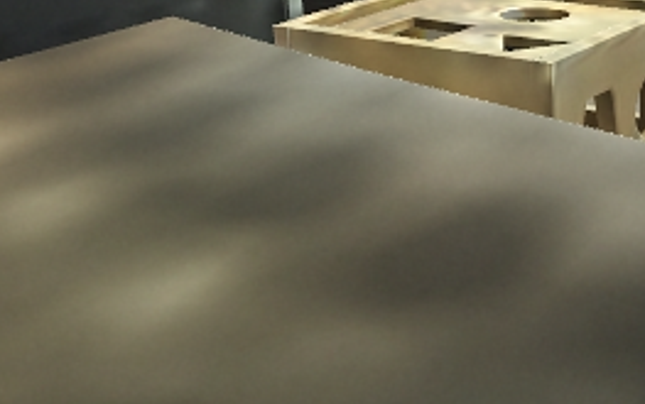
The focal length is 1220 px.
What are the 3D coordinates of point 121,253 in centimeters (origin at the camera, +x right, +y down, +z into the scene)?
(-5.2, 1.3, 32.9)

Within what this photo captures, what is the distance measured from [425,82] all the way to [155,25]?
0.132m

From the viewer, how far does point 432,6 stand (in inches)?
23.49

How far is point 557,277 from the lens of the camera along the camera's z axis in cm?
27.8

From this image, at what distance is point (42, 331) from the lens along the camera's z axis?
0.963 feet

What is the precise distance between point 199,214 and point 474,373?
0.403 ft

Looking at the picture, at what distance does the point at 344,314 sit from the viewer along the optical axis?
0.277 metres

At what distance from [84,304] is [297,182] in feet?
0.262

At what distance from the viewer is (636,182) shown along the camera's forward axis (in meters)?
0.322

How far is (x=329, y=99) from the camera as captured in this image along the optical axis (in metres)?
0.430

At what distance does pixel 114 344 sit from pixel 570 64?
253 mm

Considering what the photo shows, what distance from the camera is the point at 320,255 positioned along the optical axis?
1.011 feet

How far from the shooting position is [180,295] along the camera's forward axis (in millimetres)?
300

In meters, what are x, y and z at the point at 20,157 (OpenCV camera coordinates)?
(-0.096, -0.014, 0.413)

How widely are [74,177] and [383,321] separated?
15.1cm

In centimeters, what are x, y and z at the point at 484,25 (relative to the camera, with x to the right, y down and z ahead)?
(7.3, -8.0, 55.2)

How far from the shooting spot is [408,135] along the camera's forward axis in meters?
0.383
